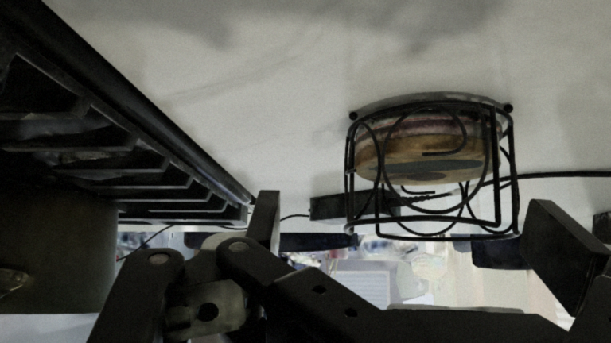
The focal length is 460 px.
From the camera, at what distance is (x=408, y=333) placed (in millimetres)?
81

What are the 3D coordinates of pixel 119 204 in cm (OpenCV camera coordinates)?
(-22.2, 3.9, 55.1)

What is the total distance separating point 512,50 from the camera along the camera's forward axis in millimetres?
236

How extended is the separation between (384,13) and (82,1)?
13.4 cm

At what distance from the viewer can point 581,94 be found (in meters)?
0.285

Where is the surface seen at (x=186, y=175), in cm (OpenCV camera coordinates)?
(-10.9, 0.3, 42.3)

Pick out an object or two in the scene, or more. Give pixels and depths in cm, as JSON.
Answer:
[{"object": "black power cable", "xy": [529, 175], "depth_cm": 46.4}, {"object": "cast iron grate", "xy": [110, 139], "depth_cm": 31.4}]

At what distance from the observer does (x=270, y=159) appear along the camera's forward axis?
0.442 m

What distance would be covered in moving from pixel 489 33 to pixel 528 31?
0.018 m

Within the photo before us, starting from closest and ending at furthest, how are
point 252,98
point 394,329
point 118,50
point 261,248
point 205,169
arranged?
1. point 394,329
2. point 261,248
3. point 118,50
4. point 252,98
5. point 205,169

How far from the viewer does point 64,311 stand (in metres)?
0.400

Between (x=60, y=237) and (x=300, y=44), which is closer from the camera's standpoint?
(x=300, y=44)

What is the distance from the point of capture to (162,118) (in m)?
0.342

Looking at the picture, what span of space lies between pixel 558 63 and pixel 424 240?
6.81 inches

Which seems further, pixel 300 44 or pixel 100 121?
pixel 100 121

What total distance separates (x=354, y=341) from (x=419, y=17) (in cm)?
16.9

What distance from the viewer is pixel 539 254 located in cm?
15.0

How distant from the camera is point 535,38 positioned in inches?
8.84
